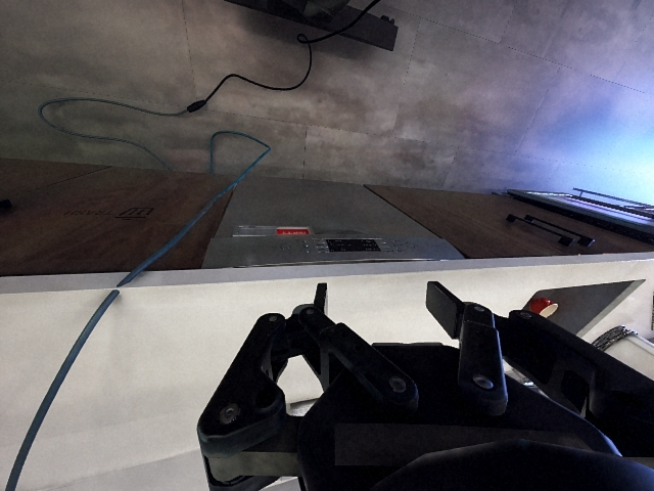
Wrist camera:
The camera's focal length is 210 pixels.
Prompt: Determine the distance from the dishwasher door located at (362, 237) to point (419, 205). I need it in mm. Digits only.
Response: 542

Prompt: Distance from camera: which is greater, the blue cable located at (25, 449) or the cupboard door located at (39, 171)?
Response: cupboard door

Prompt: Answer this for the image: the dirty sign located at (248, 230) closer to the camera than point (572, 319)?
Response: yes

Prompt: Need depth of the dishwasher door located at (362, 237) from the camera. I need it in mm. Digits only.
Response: 492

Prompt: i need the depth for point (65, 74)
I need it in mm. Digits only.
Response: 736

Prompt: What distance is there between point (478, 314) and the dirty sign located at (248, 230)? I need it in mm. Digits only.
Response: 442

